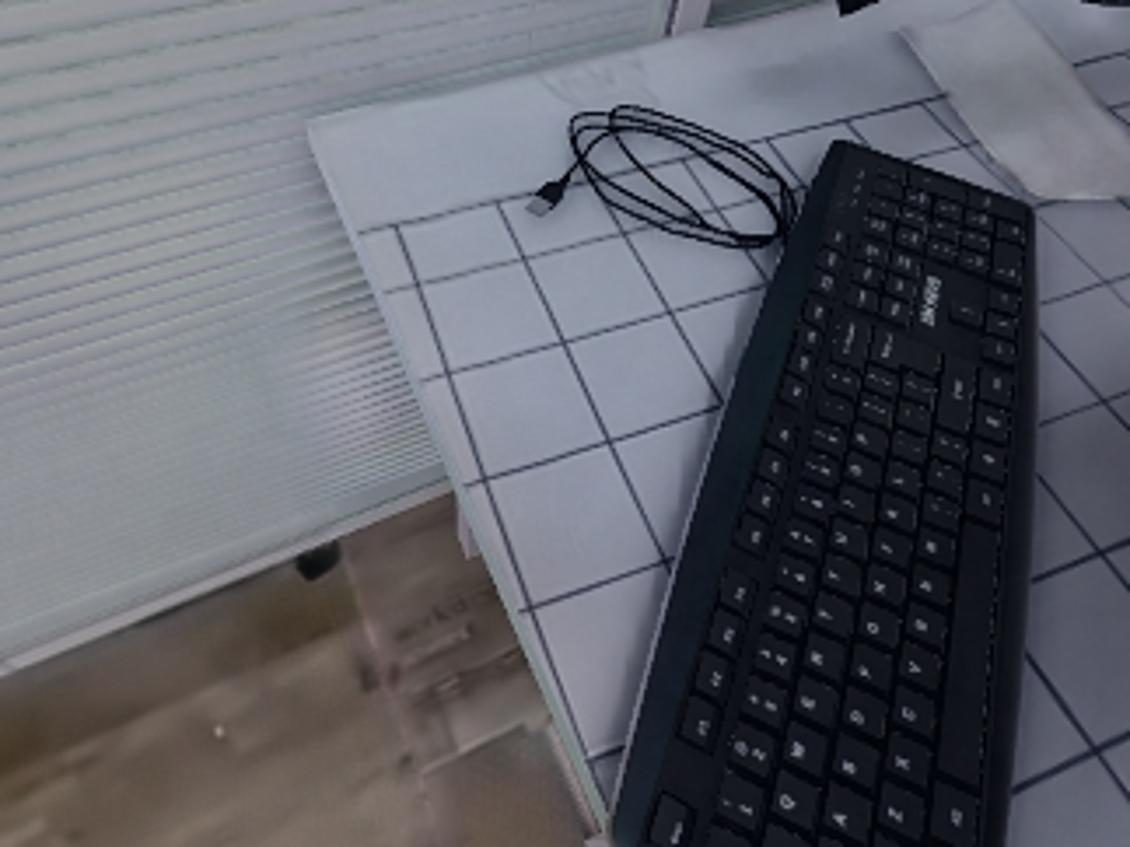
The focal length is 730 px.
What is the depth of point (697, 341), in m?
0.431
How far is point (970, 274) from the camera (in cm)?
44.3
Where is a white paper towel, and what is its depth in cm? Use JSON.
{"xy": [1016, 99], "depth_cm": 55.5}
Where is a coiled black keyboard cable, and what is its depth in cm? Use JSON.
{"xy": [554, 190], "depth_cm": 48.6}
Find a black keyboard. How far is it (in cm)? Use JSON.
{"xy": [827, 505], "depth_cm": 34.9}
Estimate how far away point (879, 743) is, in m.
0.296
